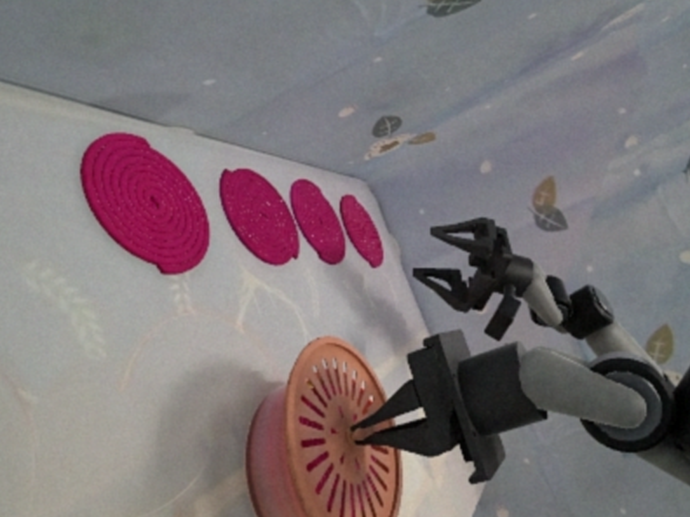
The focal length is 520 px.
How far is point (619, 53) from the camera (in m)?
0.819
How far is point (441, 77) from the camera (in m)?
0.636
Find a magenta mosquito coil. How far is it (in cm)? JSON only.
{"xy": [363, 228], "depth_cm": 84.6}
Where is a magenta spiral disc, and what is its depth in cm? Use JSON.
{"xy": [257, 199], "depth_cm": 58.9}
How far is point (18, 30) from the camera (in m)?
0.318
